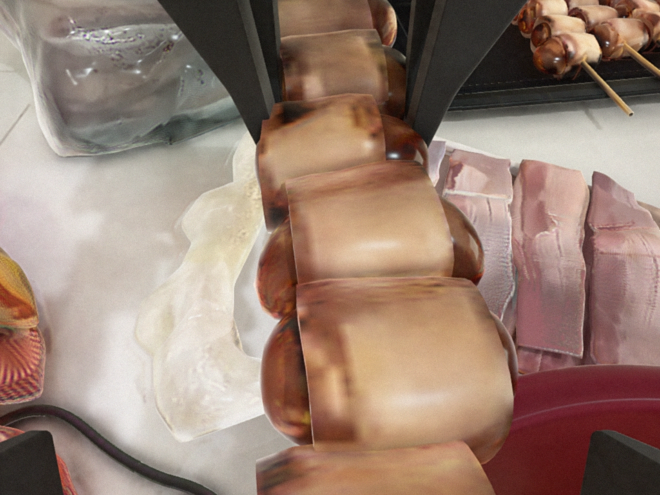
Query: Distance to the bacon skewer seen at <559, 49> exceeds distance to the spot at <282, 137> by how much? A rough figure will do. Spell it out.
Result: thirty-three centimetres
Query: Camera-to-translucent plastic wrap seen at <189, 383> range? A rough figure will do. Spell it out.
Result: twenty-four centimetres
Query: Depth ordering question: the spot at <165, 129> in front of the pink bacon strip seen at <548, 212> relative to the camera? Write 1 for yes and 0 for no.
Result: 0
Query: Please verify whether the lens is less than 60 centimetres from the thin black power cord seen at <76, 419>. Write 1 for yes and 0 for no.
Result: 1
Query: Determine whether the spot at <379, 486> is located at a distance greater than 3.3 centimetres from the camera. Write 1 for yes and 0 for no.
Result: 1
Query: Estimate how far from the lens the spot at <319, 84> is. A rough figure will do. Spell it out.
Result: fourteen centimetres
